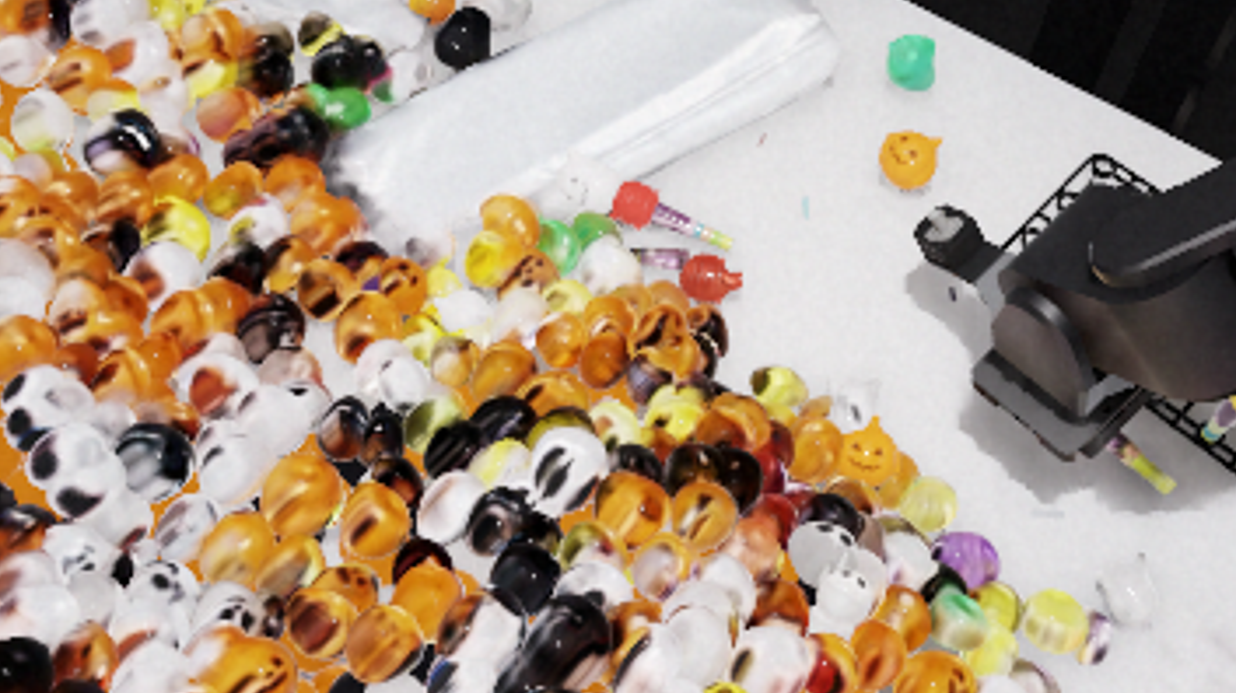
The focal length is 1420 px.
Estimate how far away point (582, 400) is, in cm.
76.7
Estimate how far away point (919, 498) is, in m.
0.758
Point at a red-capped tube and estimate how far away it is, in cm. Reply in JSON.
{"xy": [698, 278], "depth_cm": 83.2}
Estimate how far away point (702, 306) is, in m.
0.822
